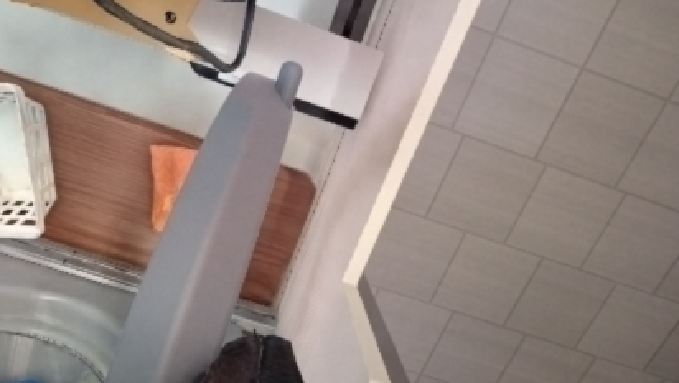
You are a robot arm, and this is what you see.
The washing machine door at <187, 274> lies at roughly 0.1 m from the camera.
The camera's distance to the white basket at <10, 139> comes out to 0.4 m.
In this photo, of point <552, 104> and point <63, 103>, the more distant one is point <552, 104>.
